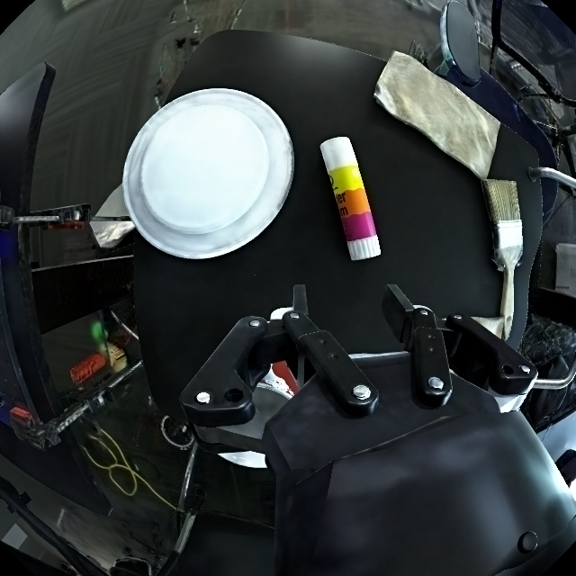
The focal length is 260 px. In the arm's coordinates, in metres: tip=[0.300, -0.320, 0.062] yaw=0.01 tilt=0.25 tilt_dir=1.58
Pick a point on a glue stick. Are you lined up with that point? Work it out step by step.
Glue stick: pixel (362, 249)
Where the gripper would land: (325, 277)
Offset right in the image ≈ 0.030 m
Offset up in the image ≈ 0.030 m
Image right, in the arm's axes = (cos(yaw), sin(yaw)) = (cos(0.01), sin(0.01)) = (1.000, 0.010)
Image up, in the arm's axes = (-sin(yaw), cos(yaw)) = (-0.010, 1.000)
Move = offset right · image right + offset up · image up = 0.030 · (1.000, 0.010) + 0.030 · (-0.010, 1.000) = (0.030, 0.030) m
New position = tip + move = (0.300, -0.320) + (0.030, 0.030) = (0.330, -0.290) m
Distance to move = √(0.030² + 0.030²) = 0.042 m
Lined up (within 0.02 m)? 0.042 ≥ 0.02, so no
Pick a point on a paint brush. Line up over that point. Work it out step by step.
Paint brush: pixel (504, 224)
Where the gripper would land: (325, 277)
Offset right in the image ≈ 0.222 m
Offset up in the image ≈ 0.067 m
Image right, in the arm's axes = (cos(yaw), sin(yaw)) = (cos(0.01), sin(0.01)) = (1.000, 0.010)
Image up, in the arm's axes = (-sin(yaw), cos(yaw)) = (-0.010, 1.000)
Move = offset right · image right + offset up · image up = 0.222 · (1.000, 0.010) + 0.067 · (-0.010, 1.000) = (0.221, 0.069) m
New position = tip + move = (0.300, -0.320) + (0.221, 0.069) = (0.521, -0.251) m
Distance to move = √(0.221² + 0.069²) = 0.232 m
Already lined up (within 0.02 m)? 0.232 ≥ 0.02, so no
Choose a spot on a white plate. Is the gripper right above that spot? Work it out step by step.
White plate: pixel (243, 168)
Where the gripper would land: (325, 277)
Offset right in the image ≈ -0.079 m
Offset up in the image ≈ 0.109 m
Image right, in the arm's axes = (cos(yaw), sin(yaw)) = (cos(0.01), sin(0.01)) = (1.000, 0.010)
Image up, in the arm's axes = (-sin(yaw), cos(yaw)) = (-0.010, 1.000)
Move = offset right · image right + offset up · image up = -0.079 · (1.000, 0.010) + 0.109 · (-0.010, 1.000) = (-0.080, 0.108) m
New position = tip + move = (0.300, -0.320) + (-0.080, 0.108) = (0.220, -0.212) m
Distance to move = √((-0.080)² + 0.108²) = 0.134 m
Lined up (within 0.02 m)? 0.134 ≥ 0.02, so no
